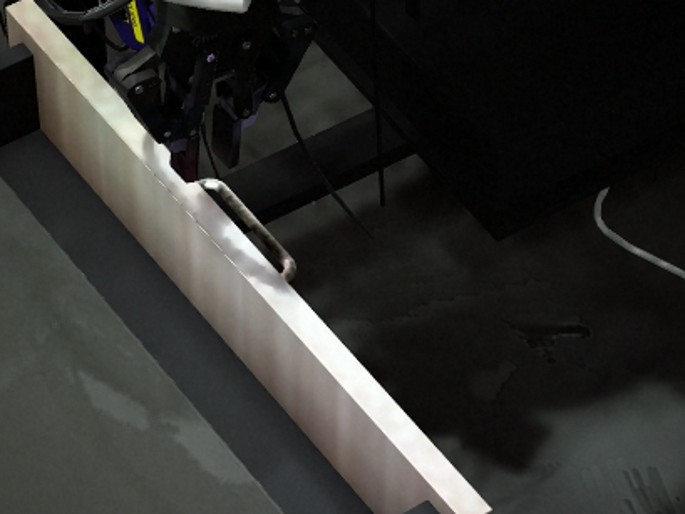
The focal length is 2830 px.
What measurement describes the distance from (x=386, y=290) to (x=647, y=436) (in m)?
0.31

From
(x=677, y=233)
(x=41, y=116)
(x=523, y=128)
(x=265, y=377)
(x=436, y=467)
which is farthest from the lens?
(x=677, y=233)

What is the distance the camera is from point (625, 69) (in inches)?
109.49

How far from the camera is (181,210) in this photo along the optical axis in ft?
5.73

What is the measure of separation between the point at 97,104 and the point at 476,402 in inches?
40.40

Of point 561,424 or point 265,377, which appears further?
point 561,424

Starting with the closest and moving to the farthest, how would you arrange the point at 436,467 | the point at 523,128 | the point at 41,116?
the point at 436,467 < the point at 41,116 < the point at 523,128

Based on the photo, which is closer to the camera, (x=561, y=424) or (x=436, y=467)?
(x=436, y=467)

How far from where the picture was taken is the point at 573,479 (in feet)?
8.85

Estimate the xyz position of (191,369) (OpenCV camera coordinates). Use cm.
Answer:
(-9.4, 7.0, 176.6)

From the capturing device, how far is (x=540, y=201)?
2790 mm

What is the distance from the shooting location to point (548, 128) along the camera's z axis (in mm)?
2728

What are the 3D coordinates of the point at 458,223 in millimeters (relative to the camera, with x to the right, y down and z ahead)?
(119, -34, 2915)

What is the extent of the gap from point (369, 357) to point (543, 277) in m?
0.21

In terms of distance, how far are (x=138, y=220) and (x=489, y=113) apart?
38.01 inches

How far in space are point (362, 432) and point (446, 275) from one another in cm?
121.8

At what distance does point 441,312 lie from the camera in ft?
9.30

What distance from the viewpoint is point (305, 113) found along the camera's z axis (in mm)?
3018

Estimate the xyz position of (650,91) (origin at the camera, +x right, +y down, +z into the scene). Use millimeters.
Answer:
(303, -163, 2785)

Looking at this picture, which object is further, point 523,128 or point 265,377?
point 523,128

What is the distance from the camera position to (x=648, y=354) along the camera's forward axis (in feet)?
9.19

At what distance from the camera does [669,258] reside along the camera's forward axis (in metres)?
2.89

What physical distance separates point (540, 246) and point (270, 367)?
118.8cm
